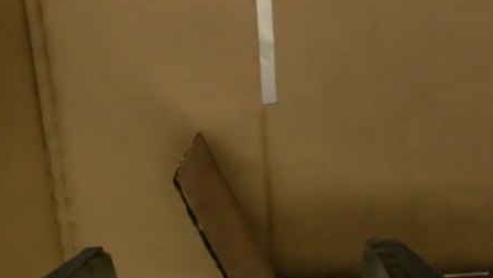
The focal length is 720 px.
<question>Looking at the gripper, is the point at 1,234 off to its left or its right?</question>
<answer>left</answer>
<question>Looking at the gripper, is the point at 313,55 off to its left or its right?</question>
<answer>right</answer>
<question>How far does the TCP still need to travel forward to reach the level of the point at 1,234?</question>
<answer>about 3.9 cm</answer>
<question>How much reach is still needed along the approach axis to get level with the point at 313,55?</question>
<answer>about 8.0 cm</answer>
